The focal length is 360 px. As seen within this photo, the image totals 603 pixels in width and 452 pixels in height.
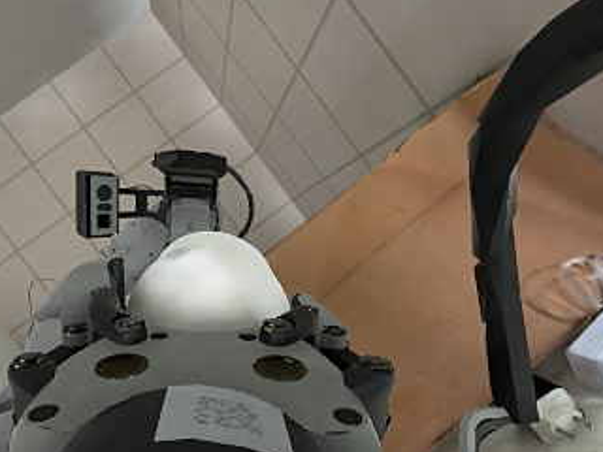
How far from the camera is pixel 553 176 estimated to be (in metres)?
0.616

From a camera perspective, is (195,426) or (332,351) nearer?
(195,426)

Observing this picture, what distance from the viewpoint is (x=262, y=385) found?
0.079 meters

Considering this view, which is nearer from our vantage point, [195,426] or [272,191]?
[195,426]

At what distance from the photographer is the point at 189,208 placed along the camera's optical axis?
1.104 ft

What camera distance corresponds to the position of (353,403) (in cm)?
7.7

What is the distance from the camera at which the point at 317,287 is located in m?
0.554

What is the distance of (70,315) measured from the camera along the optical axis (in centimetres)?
11.6

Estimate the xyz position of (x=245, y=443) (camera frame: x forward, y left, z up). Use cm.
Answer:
(4.7, 0.9, -3.0)

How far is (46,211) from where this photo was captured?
161.9cm

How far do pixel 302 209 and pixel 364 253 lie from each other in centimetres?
140.1

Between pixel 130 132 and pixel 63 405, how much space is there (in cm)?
200.5

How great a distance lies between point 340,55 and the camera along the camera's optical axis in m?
0.968

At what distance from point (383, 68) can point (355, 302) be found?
1.881 ft

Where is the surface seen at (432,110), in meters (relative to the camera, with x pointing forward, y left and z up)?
(0.860, -0.243, 0.233)

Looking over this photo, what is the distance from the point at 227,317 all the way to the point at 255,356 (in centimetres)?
4.4

